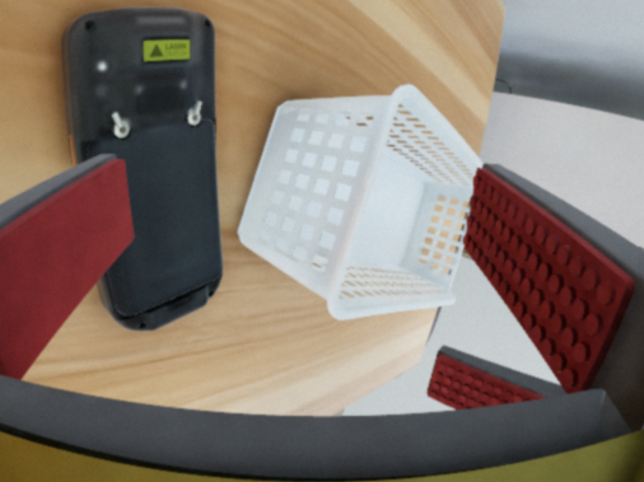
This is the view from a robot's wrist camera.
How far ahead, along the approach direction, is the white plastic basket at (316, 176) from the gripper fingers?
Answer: 10 cm
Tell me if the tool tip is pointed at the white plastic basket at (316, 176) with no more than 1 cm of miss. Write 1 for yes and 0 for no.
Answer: 0
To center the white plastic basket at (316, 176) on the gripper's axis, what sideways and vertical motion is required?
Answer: right by 1 cm, then down by 3 cm
